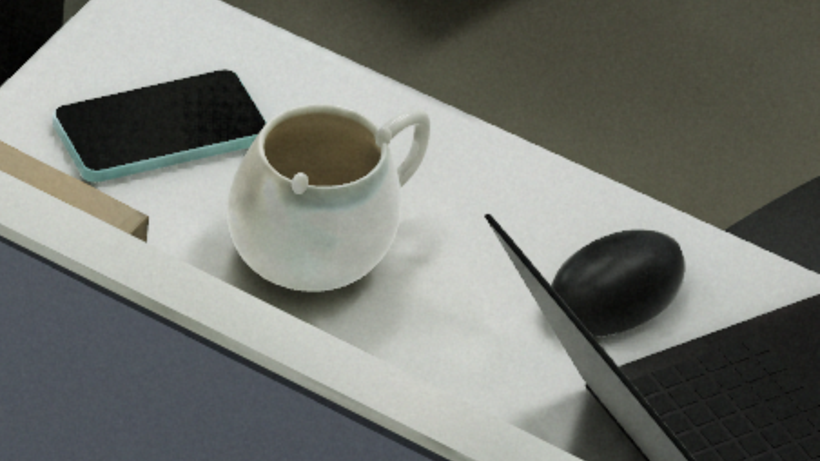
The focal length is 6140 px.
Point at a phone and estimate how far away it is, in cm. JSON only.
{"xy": [193, 107], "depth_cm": 422.8}
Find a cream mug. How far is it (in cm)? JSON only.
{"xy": [316, 227], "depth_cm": 405.2}
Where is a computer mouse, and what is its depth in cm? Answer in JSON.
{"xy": [623, 293], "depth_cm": 407.3}
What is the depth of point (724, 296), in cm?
412.3
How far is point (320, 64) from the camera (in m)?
4.283
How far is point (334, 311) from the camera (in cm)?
410.0
